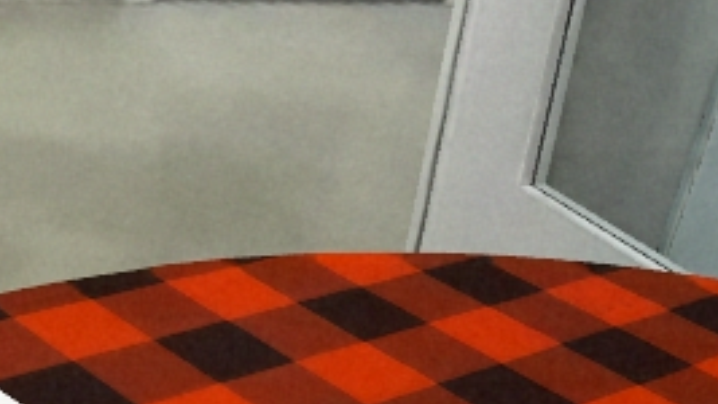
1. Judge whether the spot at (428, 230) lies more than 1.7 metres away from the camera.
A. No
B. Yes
B
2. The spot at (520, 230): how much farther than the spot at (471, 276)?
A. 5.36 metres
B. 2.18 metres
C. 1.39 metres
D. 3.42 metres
C
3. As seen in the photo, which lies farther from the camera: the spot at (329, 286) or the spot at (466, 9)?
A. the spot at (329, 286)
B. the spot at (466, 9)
B
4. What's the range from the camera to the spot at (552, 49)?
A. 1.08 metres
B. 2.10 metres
B
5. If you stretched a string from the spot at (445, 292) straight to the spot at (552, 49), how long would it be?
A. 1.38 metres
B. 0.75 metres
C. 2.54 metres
A
